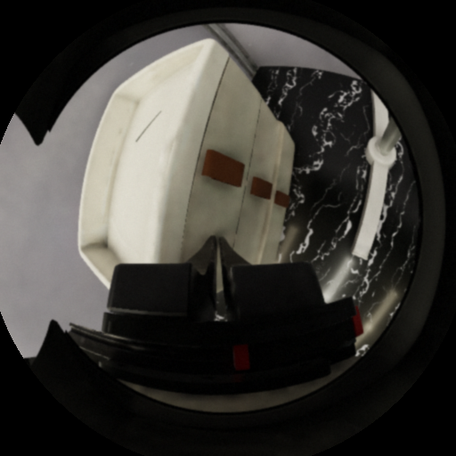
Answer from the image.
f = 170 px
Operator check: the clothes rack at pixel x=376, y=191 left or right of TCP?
right
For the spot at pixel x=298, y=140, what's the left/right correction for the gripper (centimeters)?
right: 16
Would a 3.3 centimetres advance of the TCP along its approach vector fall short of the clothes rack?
yes
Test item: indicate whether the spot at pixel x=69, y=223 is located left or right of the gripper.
left
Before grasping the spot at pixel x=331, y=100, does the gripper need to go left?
no
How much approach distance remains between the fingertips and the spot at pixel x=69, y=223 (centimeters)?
8
